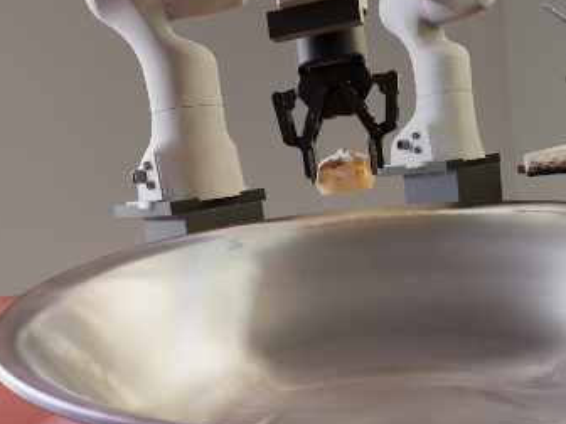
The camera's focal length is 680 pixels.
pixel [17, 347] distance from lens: 261 mm
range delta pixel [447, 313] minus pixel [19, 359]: 221 mm
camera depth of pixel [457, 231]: 481 mm
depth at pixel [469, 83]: 1398 mm
